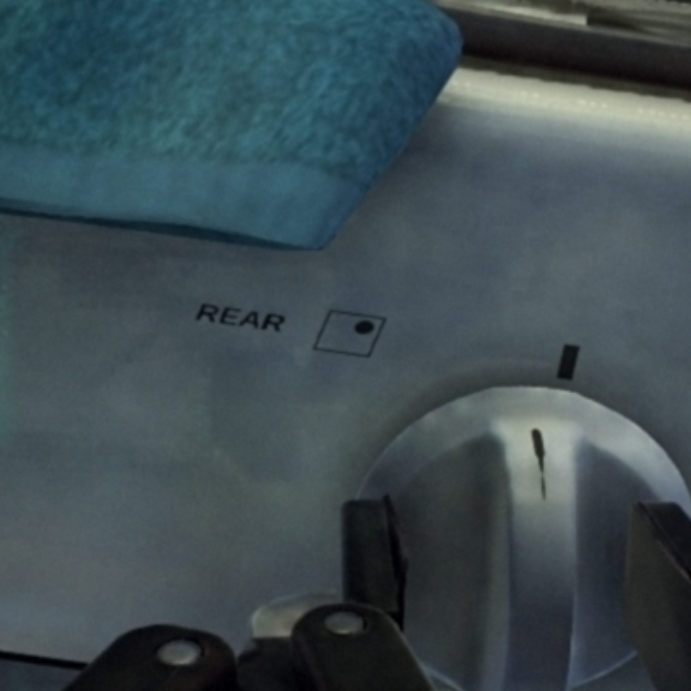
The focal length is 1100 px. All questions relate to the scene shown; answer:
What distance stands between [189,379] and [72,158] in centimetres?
5.2

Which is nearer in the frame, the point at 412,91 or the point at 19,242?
the point at 412,91

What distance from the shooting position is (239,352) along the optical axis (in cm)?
18.9

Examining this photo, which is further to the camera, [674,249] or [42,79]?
[674,249]

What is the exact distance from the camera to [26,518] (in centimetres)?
19.5

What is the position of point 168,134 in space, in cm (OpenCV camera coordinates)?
(-2.4, -2.9, 15.0)

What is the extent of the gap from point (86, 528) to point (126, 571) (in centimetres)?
1.0

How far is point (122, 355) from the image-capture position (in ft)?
0.62

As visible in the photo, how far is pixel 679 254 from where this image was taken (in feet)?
0.60

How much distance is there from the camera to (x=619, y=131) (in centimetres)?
18.1

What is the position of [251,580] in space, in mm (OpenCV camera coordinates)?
(-17, 42, 196)

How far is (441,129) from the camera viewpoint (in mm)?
179

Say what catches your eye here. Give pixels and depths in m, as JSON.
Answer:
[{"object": "blue towel", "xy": [72, 28], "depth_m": 0.154}]

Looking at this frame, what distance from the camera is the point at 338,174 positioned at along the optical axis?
146 millimetres

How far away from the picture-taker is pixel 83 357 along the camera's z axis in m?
0.19

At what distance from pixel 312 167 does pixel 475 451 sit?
5.5 cm

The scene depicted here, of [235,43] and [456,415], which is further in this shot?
[456,415]
